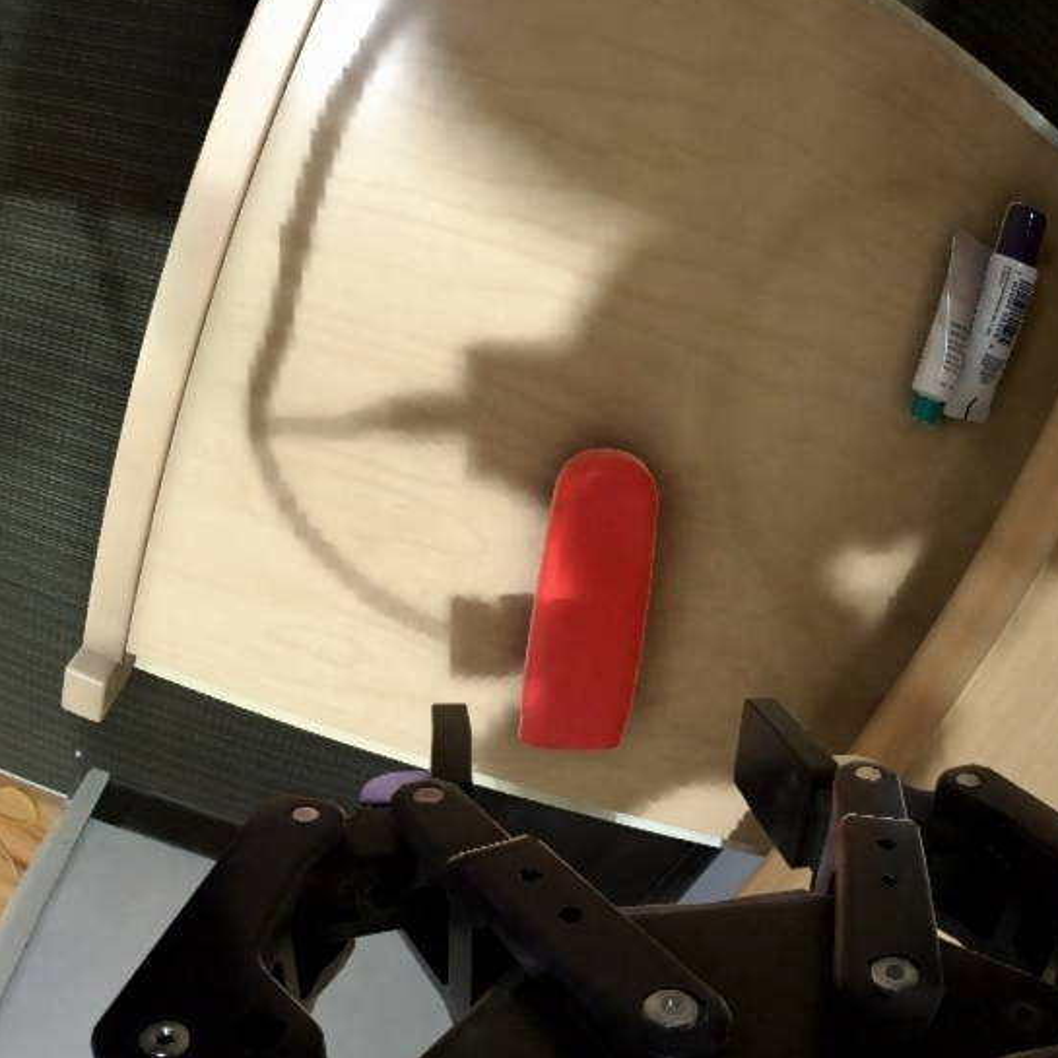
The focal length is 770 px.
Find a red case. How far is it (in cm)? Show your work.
Location: (598, 563)
Edge pixels: (535, 592), (646, 609)
Size in pixels = sqrt((646 - 535)**2 + (609 - 592)**2) = 112 px
Actual size ~ 3.9 cm
Depth = focal length * actual size / size in pixels = 770 * 3.9 / 112 = 26.8 cm
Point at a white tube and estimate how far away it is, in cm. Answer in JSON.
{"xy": [944, 344], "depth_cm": 22.3}
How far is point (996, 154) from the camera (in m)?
0.20
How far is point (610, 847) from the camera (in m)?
0.98
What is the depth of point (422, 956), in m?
0.11
